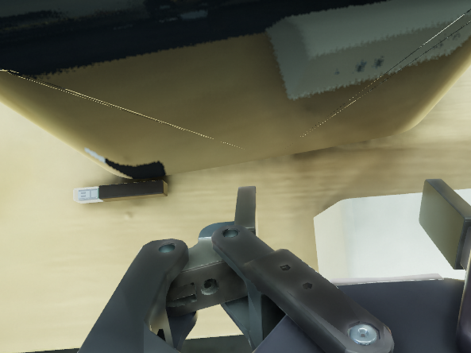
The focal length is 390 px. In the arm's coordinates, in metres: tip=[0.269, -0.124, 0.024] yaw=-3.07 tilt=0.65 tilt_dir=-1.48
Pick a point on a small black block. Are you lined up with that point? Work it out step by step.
Small black block: at (103, 195)
Where the gripper would land if lowered vertically: (319, 223)
Offset right in the picture ≈ -0.142 m
Offset up in the picture ≈ 0.026 m
Picture right, in the arm's axes = (cos(yaw), sin(yaw)) = (cos(-3.07), sin(-3.07)) = (-0.997, -0.072)
Picture up, in the arm's axes = (-sin(yaw), cos(yaw)) = (0.072, -0.997)
Move = offset right * picture right + offset up * picture up = -0.142 * (-0.997, -0.072) + 0.026 * (0.072, -0.997) = (0.143, -0.016) m
New position = tip + move = (0.269, -0.124) + (0.143, -0.016) = (0.412, -0.140) m
Distance to move = sqrt(0.143^2 + (-0.016)^2) = 0.144 m
Lined up (within 0.02 m)? 0.144 >= 0.02, so no
